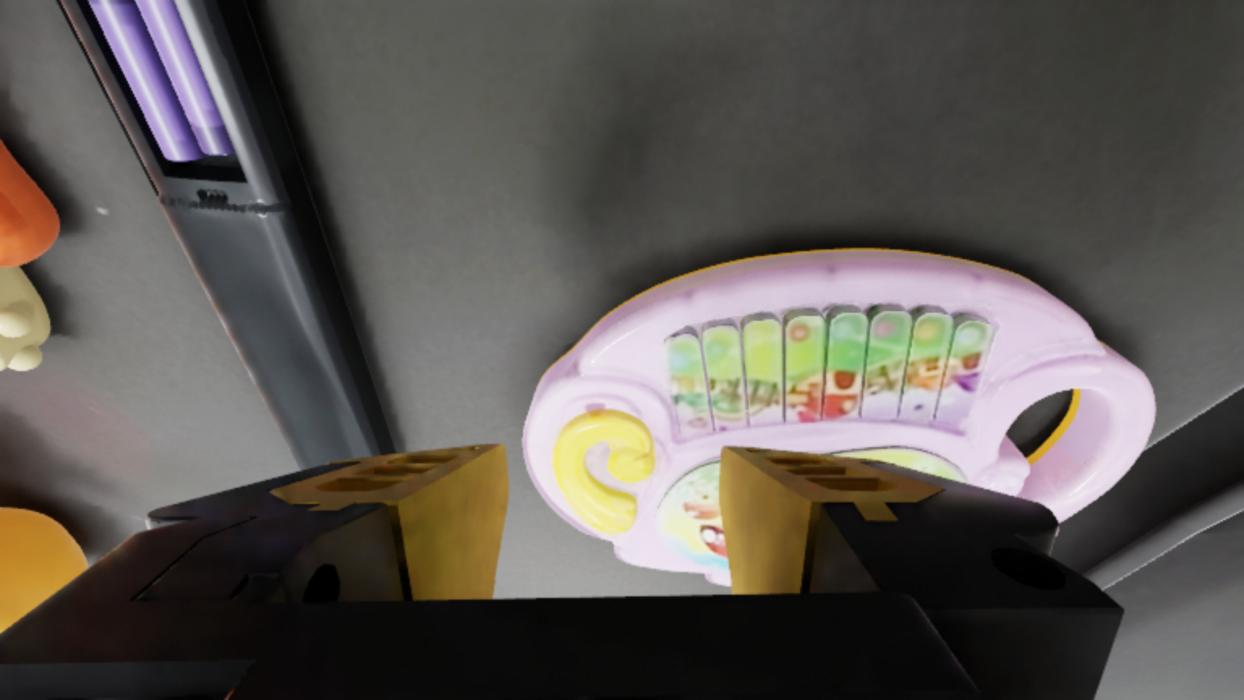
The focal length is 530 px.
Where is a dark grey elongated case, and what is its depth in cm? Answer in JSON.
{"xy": [321, 378], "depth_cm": 18.6}
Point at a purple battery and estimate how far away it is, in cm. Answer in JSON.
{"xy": [174, 29], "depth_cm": 12.0}
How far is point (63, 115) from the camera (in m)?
0.151
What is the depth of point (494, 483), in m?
0.112
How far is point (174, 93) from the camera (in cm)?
13.2
